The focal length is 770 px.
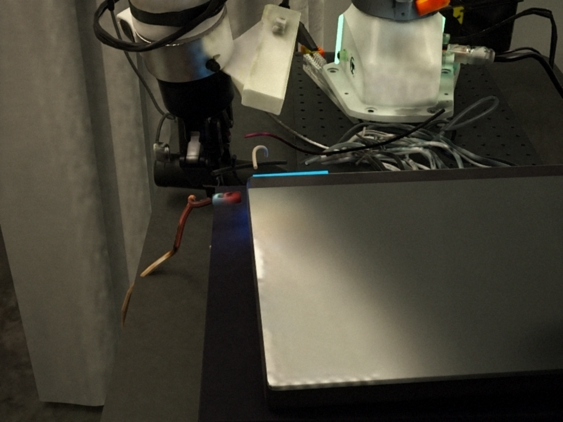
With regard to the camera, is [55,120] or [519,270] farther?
[55,120]

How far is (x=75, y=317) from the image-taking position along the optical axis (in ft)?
5.654

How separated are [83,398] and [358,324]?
4.834 feet

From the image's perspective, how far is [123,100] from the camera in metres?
1.469

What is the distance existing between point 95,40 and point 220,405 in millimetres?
1121

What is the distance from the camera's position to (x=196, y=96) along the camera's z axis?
29.37 inches

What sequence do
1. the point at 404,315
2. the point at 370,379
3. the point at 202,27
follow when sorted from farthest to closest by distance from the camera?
the point at 202,27
the point at 404,315
the point at 370,379

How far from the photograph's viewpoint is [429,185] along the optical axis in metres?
0.678

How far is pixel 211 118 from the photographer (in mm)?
801

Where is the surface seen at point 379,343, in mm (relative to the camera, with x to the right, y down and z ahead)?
(64, 86, 505)

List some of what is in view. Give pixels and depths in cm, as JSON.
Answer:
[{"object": "laptop", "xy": [341, 243], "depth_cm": 60.2}]

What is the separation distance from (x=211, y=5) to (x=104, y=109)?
953mm

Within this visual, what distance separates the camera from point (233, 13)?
1.453m

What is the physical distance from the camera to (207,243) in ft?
2.746

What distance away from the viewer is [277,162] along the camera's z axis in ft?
2.642

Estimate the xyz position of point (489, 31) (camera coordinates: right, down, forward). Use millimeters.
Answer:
(310, -269, 1156)

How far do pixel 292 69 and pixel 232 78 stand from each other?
0.487 m

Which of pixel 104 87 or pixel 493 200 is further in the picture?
pixel 104 87
